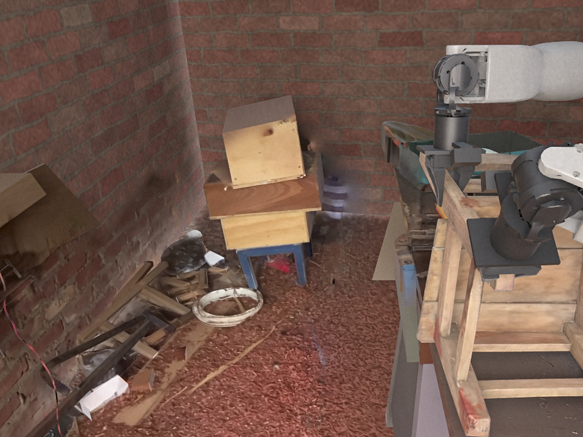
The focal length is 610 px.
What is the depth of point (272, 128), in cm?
238.9
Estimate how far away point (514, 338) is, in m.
1.083
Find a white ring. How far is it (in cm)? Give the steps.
Position in the image: (226, 320)
Edge pixels: (199, 311), (263, 302)
Span in the image = √((263 - 199)² + (311 - 302)²) = 65 px
Actual span ≈ 28.5 cm
Depth = focal length × actual span / span in the image = 610 × 28.5 / 65 = 267.5 cm
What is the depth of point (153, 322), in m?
2.585
